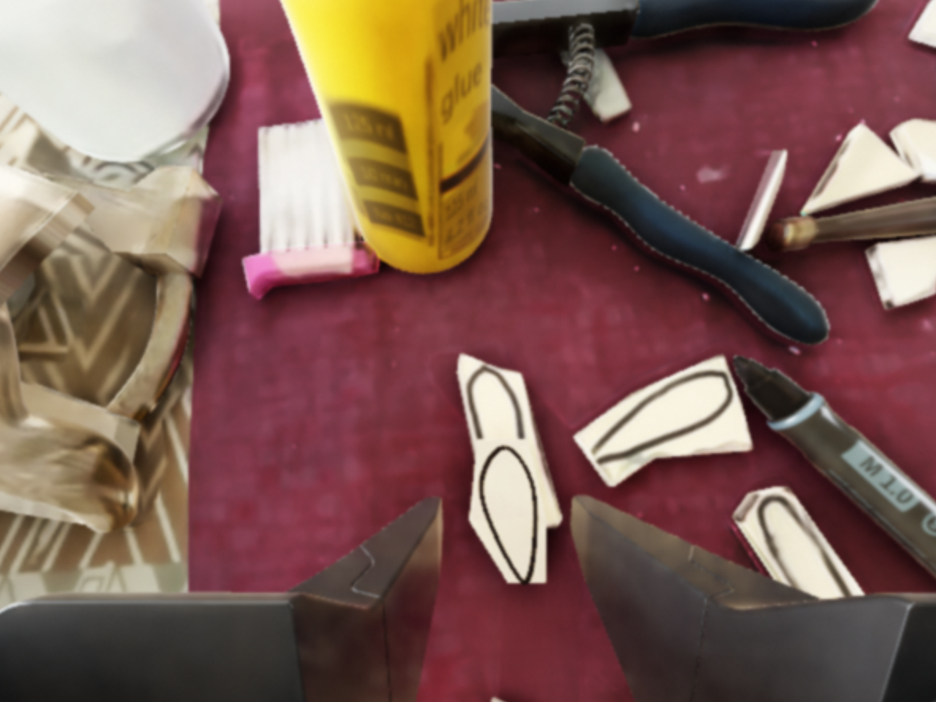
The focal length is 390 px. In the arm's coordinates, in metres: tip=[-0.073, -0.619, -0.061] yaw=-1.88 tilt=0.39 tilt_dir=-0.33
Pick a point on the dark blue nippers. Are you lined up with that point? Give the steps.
Dark blue nippers: at (783, 305)
Where the gripper would land: (501, 509)
Error right in the picture: about 0.091 m
Error up in the picture: about 0.063 m
Picture right, in the arm's axes = (cos(yaw), sin(yaw)) = (cos(-1.88), sin(-1.88)) = (-0.304, -0.953)
Picture up, in the arm's axes = (-sin(yaw), cos(yaw)) = (0.953, -0.304)
Move = error right * picture right + error up * picture up = 0.091 * (-0.304, -0.953) + 0.063 * (0.953, -0.304) = (0.032, -0.106) m
New position = tip + move = (-0.073, -0.619) + (0.032, -0.106) = (-0.041, -0.725) m
Length of the move = sqrt(0.032^2 + (-0.106)^2) = 0.111 m
Lined up (within 0.02 m)? 0.111 >= 0.02, so no
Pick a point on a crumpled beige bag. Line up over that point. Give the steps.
Crumpled beige bag: at (159, 230)
Where the gripper would land: (501, 509)
Error right in the picture: about -0.108 m
Error up in the picture: about 0.089 m
Picture right, in the arm's axes = (cos(yaw), sin(yaw)) = (cos(-1.88), sin(-1.88)) = (-0.304, -0.953)
Picture up, in the arm's axes = (-sin(yaw), cos(yaw)) = (0.953, -0.304)
Move = error right * picture right + error up * picture up = -0.108 * (-0.304, -0.953) + 0.089 * (0.953, -0.304) = (0.118, 0.076) m
New position = tip + move = (-0.073, -0.619) + (0.118, 0.076) = (0.045, -0.543) m
Length of the move = sqrt(0.118^2 + 0.076^2) = 0.140 m
Already lined up (within 0.02 m)? 0.140 >= 0.02, so no
